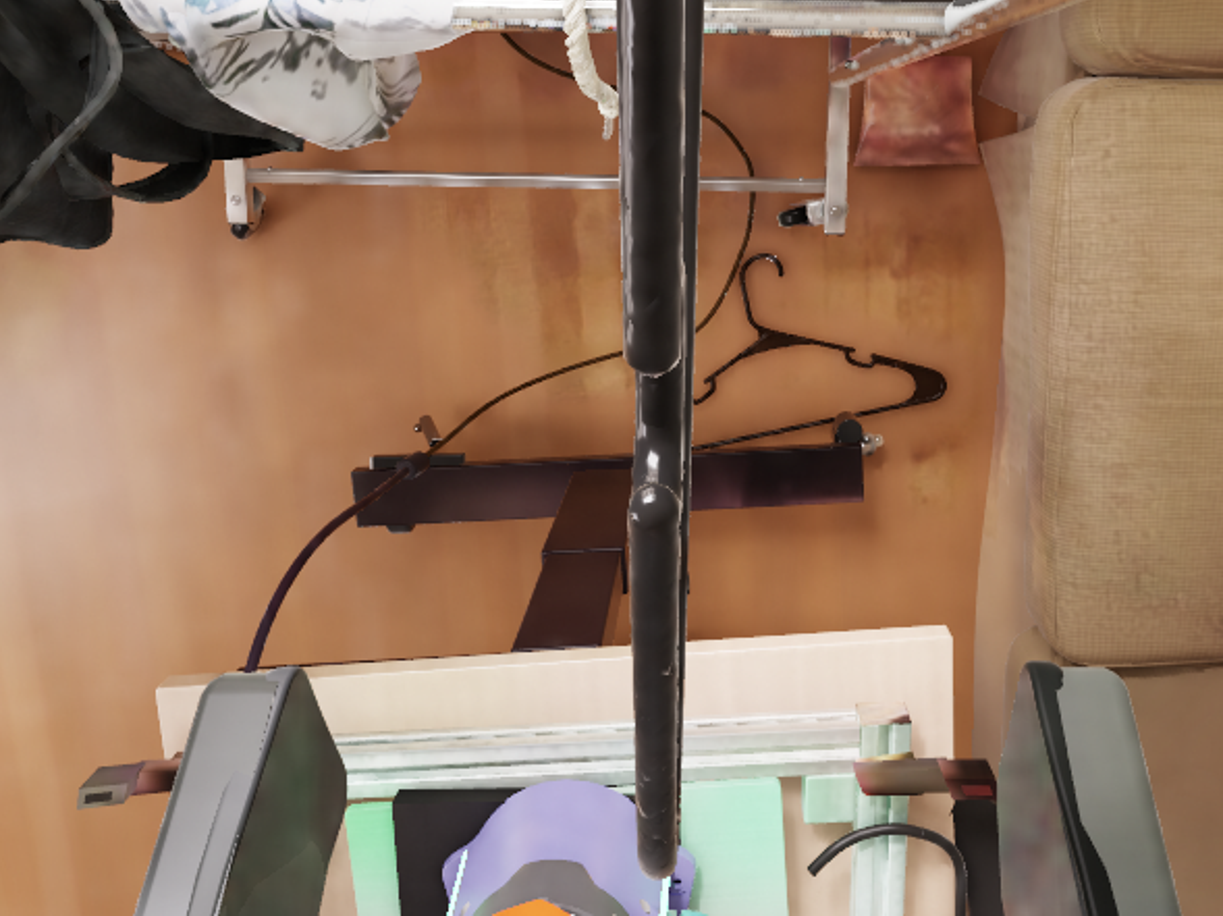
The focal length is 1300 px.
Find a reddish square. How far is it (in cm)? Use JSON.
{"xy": [922, 106], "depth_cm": 156.7}
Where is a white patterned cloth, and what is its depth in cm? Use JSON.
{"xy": [341, 90], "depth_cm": 97.6}
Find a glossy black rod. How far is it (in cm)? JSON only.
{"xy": [663, 381], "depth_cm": 17.1}
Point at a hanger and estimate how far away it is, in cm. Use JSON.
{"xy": [925, 387], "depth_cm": 168.4}
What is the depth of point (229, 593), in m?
1.746
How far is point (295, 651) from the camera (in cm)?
176.4
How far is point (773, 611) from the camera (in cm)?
175.5
